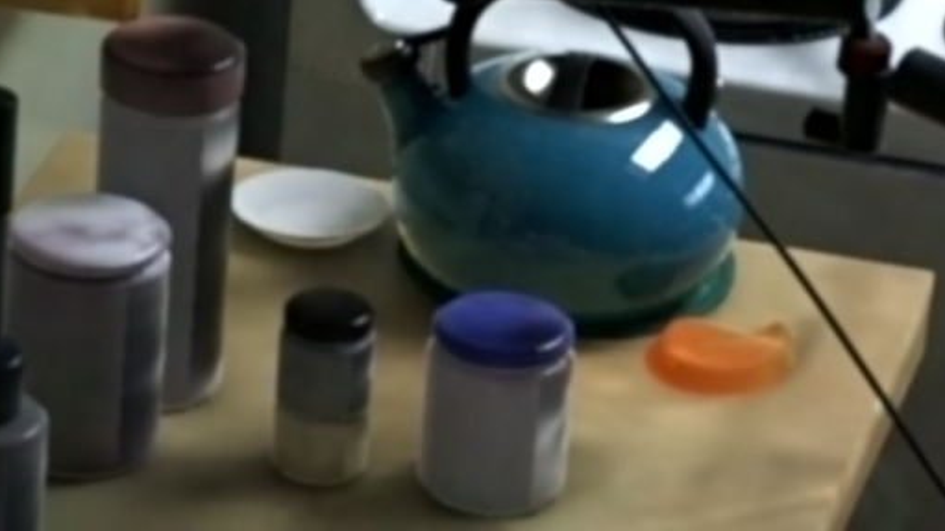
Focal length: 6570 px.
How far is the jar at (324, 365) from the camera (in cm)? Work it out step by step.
Actual size ≈ 10.6 cm
Opposite edges: (317, 482), (330, 287)
Size in the image = √((330 - 317)² + (482 - 287)²) = 195 px
Depth = focal length · actual size / size in the image = 6570 · 10.6 / 195 = 357.1 cm
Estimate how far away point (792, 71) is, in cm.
414.9
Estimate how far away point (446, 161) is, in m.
3.752
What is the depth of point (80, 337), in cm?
350.8
